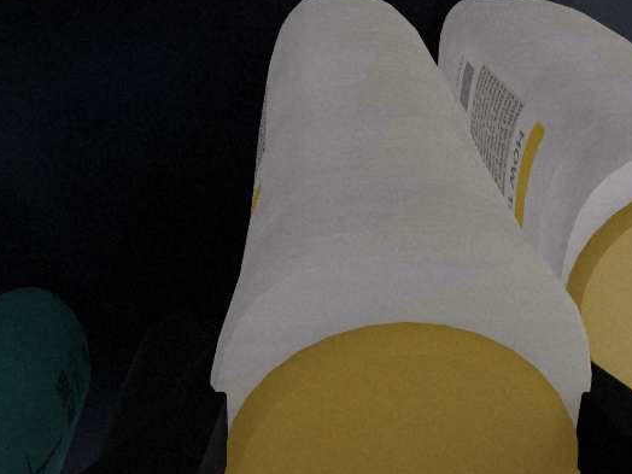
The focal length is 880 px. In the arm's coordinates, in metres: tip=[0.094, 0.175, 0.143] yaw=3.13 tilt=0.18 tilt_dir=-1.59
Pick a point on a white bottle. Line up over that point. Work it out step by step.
White bottle: at (370, 162)
Going straight down, the gripper lands at: (335, 75)
Gap right in the picture: about -0.003 m
Gap up in the picture: about 0.030 m, ignoring height (the point only appears below the landing spot because of the viewpoint)
Picture right, in the arm's axes = (cos(yaw), sin(yaw)) = (cos(3.13), sin(3.13)) = (-1.000, 0.012)
Picture up, in the arm's axes = (-sin(yaw), cos(yaw)) = (-0.012, -1.000)
Move = gap right * picture right + gap up * picture up = -0.003 * (-1.000, 0.012) + 0.030 * (-0.012, -1.000) = (0.003, -0.030) m
New position = tip + move = (0.094, 0.175) + (0.003, -0.030) = (0.097, 0.145) m
Length of the move = sqrt(0.003^2 + (-0.030)^2) = 0.030 m
Lined up before the move (within 0.02 m)? 0.030 >= 0.02, so no
